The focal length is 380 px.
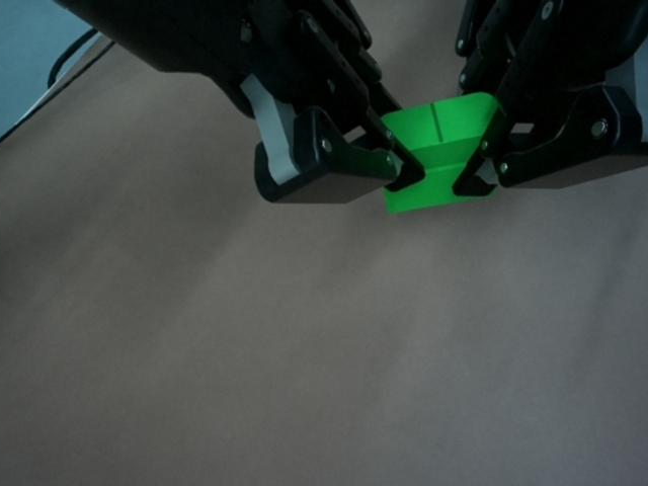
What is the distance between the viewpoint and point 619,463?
0.23 meters

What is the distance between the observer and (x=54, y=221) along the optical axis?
454 mm

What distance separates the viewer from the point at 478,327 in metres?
0.29

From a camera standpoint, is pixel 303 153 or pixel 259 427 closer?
pixel 303 153

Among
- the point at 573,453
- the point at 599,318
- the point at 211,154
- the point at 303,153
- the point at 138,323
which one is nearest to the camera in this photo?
the point at 303,153

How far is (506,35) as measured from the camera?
167 mm

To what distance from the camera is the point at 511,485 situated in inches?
9.53

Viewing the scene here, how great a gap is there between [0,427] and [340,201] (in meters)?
0.41

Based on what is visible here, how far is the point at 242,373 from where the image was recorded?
31.4 cm

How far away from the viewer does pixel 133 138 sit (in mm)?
485

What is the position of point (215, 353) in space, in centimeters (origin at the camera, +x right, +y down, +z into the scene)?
(-9.6, 9.7, 32.8)

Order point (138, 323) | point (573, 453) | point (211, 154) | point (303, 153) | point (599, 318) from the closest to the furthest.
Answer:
1. point (303, 153)
2. point (573, 453)
3. point (599, 318)
4. point (138, 323)
5. point (211, 154)

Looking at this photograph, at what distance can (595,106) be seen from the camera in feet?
0.39

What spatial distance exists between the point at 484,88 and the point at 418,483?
0.806ft

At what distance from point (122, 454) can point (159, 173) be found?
29.3cm

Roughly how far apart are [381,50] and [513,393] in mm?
376

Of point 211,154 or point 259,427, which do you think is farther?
point 211,154

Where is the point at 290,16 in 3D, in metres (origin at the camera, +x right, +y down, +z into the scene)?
(-0.012, -0.079, 0.131)

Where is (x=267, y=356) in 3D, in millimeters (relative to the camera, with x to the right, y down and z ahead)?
(-47, 95, 315)

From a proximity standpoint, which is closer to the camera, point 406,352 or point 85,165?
point 406,352

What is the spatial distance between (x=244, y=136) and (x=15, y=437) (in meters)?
0.37

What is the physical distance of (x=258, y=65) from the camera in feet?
0.37

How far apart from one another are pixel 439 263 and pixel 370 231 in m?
0.07
